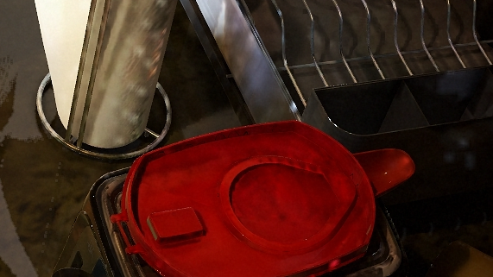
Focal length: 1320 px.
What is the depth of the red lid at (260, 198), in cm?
98.0
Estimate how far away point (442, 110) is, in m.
1.170
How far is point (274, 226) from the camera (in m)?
0.952
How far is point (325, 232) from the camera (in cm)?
94.9
